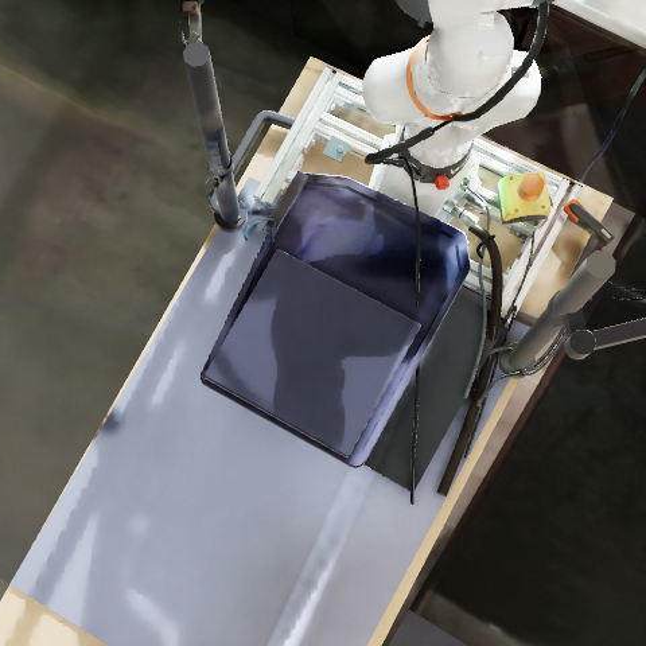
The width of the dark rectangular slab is 0.26 metres.
